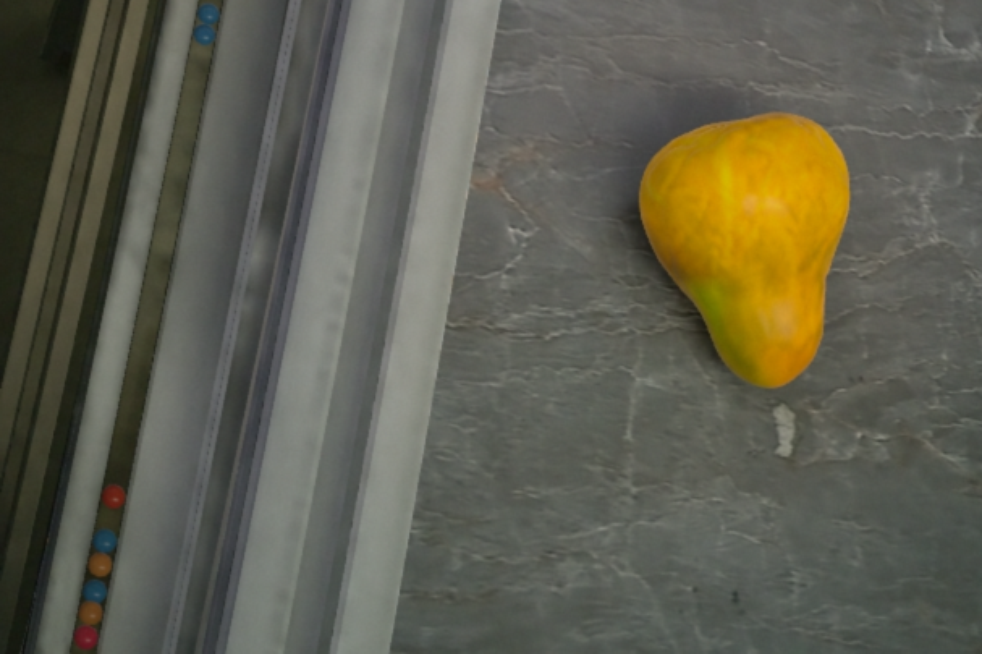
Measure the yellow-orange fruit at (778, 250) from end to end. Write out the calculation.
Real size ≈ 7.2 cm
Edge pixels: (700, 128), (823, 320)
Size in pixels = sqrt((823 - 700)^2 + (320 - 128)^2) = 228 px
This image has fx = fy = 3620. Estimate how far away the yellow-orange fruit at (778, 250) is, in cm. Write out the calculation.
Depth = focal length * real size / size in pixels = 3620 * 7.2 / 228 = 114.3 cm
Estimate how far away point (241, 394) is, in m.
1.110
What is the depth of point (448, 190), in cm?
69.7
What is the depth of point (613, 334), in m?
1.145
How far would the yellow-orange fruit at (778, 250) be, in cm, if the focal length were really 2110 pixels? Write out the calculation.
Depth = focal length * real size / size in pixels = 2110 * 7.2 / 228 = 66.6 cm
